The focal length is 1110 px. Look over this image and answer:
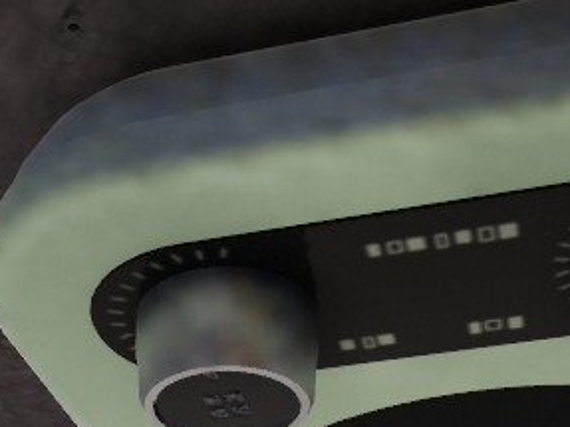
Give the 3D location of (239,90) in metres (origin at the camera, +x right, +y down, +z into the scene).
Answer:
(-0.008, -0.021, 0.193)

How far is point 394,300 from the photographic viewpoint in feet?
0.696

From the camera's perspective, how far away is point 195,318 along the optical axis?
196 millimetres

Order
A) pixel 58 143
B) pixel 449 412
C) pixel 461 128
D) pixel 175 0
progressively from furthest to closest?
pixel 449 412 → pixel 175 0 → pixel 58 143 → pixel 461 128

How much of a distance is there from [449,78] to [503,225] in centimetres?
2.9

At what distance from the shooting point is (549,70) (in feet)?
0.583

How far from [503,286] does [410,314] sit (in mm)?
19

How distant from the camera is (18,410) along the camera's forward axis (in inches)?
14.14

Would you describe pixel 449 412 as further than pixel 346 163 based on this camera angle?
Yes

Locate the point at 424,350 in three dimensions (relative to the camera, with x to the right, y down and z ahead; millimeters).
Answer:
(28, 28, 227)

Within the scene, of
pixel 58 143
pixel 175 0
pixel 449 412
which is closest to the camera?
pixel 58 143

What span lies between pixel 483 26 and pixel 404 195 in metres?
0.033

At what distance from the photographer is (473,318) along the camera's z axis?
0.218 metres

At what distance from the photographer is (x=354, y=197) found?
0.617ft

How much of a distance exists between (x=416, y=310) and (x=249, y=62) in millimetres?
58

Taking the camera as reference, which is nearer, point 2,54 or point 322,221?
point 322,221

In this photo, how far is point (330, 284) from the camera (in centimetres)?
20.7

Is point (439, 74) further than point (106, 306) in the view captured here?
No

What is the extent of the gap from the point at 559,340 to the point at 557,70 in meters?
0.070

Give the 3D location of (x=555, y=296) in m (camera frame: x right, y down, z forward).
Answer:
(0.051, 0.016, 0.213)

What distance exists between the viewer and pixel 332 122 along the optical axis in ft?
0.595

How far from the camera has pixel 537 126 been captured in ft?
0.576
